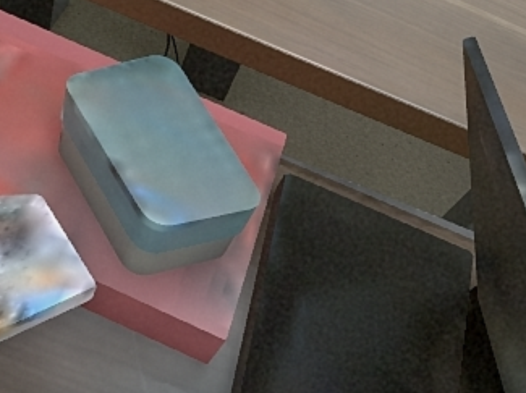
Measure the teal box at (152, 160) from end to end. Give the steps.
Actual size ~ 12.4 cm
Edge pixels: (100, 68), (208, 260)
Size in pixels = sqrt((208 - 100)**2 + (260 - 68)**2) = 220 px
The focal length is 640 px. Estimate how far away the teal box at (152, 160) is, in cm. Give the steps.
Distance = focal length * actual size / size in pixels = 640 * 12.4 / 220 = 36.1 cm
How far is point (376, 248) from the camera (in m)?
0.429
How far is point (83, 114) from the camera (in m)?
0.340
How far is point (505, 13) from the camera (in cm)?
58.4
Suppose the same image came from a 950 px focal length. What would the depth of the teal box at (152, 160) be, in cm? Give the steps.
Distance = focal length * actual size / size in pixels = 950 * 12.4 / 220 = 53.5 cm
